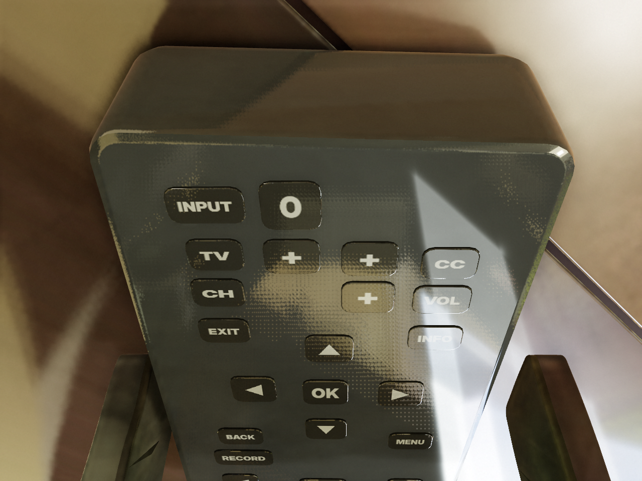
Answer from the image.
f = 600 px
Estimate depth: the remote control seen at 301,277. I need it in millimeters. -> 81
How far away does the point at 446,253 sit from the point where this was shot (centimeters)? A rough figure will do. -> 8
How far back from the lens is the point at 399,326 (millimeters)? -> 88
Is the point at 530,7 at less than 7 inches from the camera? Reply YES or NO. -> YES
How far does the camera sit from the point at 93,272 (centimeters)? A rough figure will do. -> 12
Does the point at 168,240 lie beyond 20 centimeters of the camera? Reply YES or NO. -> NO
